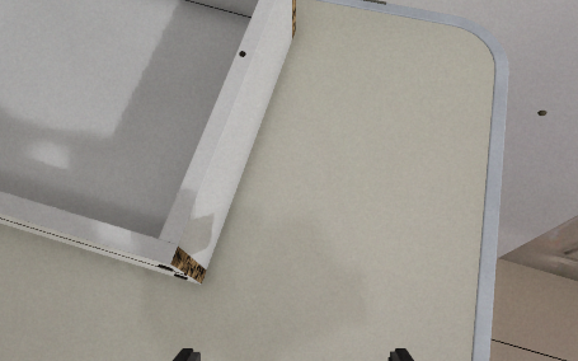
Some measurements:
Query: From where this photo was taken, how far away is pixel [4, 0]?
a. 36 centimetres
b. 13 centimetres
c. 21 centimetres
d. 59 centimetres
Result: a
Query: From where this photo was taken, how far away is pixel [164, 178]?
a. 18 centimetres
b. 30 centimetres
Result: b
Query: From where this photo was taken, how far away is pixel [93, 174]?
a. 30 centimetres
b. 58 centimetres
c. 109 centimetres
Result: a
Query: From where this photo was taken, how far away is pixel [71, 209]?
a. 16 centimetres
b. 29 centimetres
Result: b
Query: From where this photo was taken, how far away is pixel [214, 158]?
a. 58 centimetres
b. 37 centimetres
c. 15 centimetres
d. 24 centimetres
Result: d
